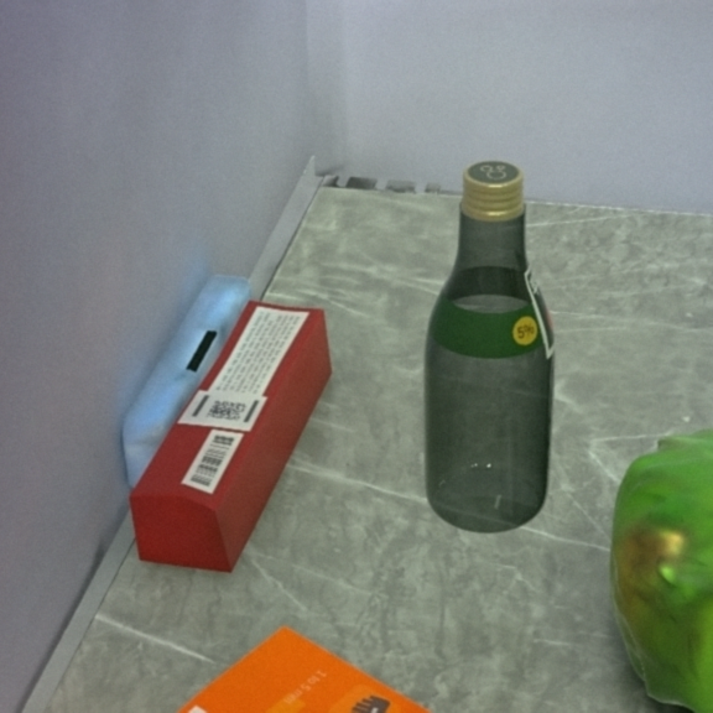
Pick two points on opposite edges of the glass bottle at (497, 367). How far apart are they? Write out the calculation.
True span ≈ 6.4 cm
Edge pixels: (423, 367), (554, 367)
Apparent span = 554 - 423 = 131 px
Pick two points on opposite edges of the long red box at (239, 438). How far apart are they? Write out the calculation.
True span ≈ 6.5 cm
Edge pixels: (181, 409), (287, 462)
Apparent span = √((287 - 181)² + (462 - 409)²) = 119 px
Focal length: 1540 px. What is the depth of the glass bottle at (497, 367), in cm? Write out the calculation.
Distance = focal length × true span / apparent span = 1540 × 6.4 / 131 = 75.2 cm
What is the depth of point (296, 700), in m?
0.65
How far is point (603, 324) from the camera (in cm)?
96.5
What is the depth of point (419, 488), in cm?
81.9
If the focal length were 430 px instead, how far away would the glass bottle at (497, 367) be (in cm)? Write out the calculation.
Distance = focal length × true span / apparent span = 430 × 6.4 / 131 = 21.0 cm
